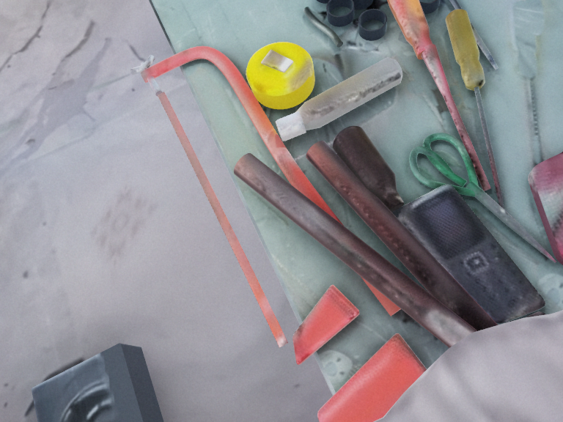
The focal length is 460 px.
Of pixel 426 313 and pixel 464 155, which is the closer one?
pixel 426 313

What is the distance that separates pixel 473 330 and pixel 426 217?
0.344ft

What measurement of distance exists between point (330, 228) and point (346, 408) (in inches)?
5.44

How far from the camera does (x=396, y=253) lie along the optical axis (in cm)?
38.3

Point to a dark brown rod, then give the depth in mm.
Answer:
(323, 222), 378 mm

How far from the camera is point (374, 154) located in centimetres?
40.9

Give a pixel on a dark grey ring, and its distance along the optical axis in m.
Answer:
(331, 18), 0.496 m

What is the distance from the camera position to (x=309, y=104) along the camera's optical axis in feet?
1.45

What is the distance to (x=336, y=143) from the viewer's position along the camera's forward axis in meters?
0.42

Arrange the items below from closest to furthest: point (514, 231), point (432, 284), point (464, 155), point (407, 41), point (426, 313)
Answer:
point (426, 313) < point (432, 284) < point (514, 231) < point (464, 155) < point (407, 41)

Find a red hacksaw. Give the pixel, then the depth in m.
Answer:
(223, 64), 0.498 m

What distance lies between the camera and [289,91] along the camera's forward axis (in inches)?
17.71

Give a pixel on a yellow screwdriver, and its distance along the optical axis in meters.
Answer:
(461,34), 0.449 meters

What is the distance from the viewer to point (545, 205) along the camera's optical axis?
0.39m

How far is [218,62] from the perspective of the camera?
50.1cm

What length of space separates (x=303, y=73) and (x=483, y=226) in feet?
0.72

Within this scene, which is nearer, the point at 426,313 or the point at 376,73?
the point at 426,313

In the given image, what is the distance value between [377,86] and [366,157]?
0.08 metres

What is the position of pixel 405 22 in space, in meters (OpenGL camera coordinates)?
(0.122, 0.186, -0.455)

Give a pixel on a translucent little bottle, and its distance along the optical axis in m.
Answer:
[326,103], 0.438 m

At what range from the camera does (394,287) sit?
351mm

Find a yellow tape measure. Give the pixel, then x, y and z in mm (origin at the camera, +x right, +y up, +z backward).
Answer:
(284,69), at (3, 139, -453)

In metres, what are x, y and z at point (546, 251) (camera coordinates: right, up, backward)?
(0.217, -0.033, -0.379)
